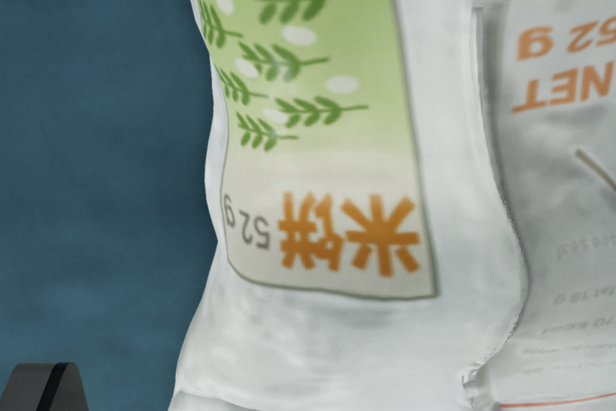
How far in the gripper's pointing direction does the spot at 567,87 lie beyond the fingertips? 0.031 m
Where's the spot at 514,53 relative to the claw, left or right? Right
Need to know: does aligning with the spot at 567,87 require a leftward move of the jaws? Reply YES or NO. NO
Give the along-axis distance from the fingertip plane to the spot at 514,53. 0.025 m
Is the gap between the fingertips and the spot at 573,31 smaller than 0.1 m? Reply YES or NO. YES
